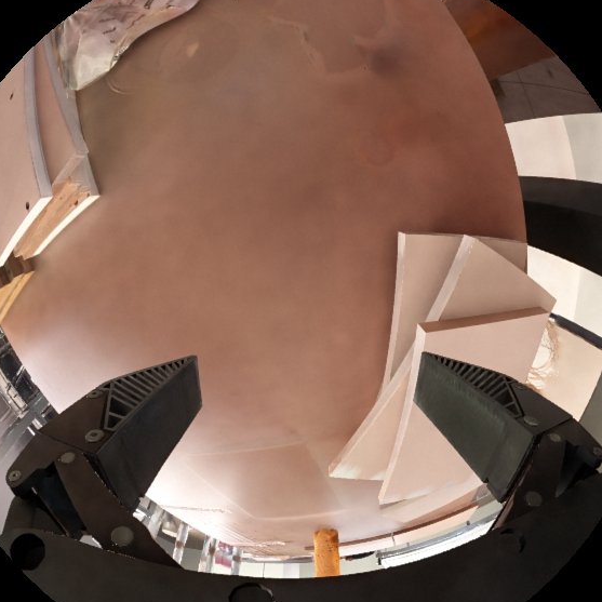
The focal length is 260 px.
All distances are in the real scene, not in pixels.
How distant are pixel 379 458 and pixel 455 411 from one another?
0.731 ft

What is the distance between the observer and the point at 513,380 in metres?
0.070

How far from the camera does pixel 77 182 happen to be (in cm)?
15.0

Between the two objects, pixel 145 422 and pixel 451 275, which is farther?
pixel 451 275

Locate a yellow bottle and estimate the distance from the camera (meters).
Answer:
[326, 557], 0.394 meters

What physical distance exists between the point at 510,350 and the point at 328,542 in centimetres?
62.6

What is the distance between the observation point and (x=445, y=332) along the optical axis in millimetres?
166

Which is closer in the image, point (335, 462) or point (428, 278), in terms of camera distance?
point (428, 278)

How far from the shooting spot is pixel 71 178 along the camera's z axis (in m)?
0.142

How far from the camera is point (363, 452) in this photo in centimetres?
24.0

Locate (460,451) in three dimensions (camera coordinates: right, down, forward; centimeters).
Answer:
(5.9, 5.3, 6.9)

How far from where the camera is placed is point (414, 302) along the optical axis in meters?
0.206

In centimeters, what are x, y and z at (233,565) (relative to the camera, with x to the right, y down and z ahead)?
(-39.9, 164.5, 93.5)

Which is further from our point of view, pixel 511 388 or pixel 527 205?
pixel 527 205

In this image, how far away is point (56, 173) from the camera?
12.5 cm

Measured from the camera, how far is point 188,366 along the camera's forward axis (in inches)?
3.79

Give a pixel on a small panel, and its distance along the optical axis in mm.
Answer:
(463, 294), 171 mm

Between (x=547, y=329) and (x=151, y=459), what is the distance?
158.0 cm

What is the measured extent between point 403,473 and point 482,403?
0.256 m
